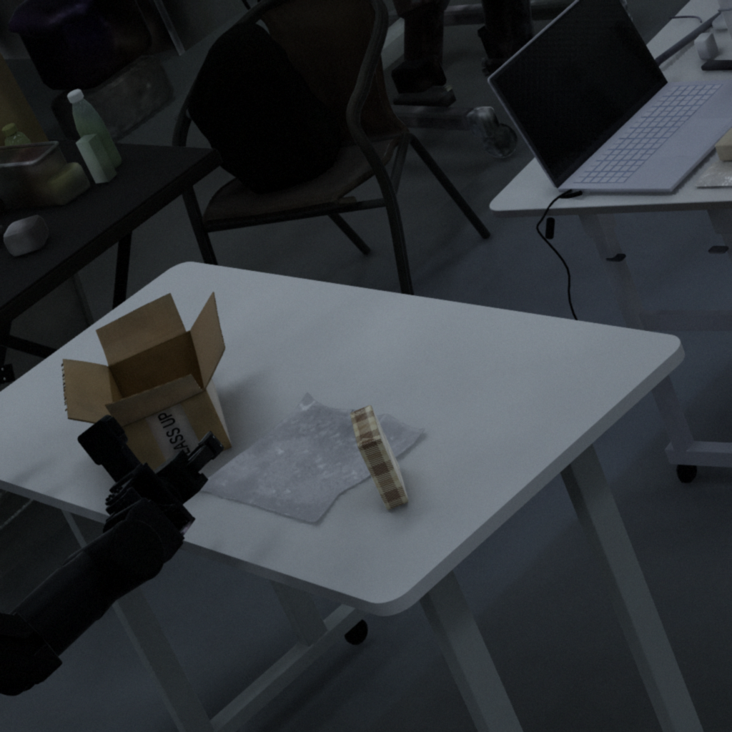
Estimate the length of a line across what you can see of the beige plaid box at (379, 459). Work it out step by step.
Real size ≈ 13.9 cm
Edge pixels: (357, 410), (400, 505)
Size in pixels = sqrt((400 - 357)^2 + (505 - 410)^2) = 104 px
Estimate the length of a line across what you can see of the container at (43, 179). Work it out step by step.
Real size ≈ 13.6 cm
Edge pixels: (41, 142), (46, 205)
Size in pixels = sqrt((46 - 41)^2 + (205 - 142)^2) = 63 px
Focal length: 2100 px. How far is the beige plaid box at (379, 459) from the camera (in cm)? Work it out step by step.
Depth = focal length * real size / size in pixels = 2100 * 13.9 / 104 = 280.7 cm
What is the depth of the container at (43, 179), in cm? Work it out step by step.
Depth = focal length * real size / size in pixels = 2100 * 13.6 / 63 = 453.3 cm
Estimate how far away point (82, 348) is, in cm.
354.6
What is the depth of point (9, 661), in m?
2.30
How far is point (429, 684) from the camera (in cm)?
375.0
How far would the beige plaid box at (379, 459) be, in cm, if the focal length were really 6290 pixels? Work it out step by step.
Depth = focal length * real size / size in pixels = 6290 * 13.9 / 104 = 840.7 cm
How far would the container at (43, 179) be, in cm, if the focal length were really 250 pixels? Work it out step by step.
Depth = focal length * real size / size in pixels = 250 * 13.6 / 63 = 54.0 cm
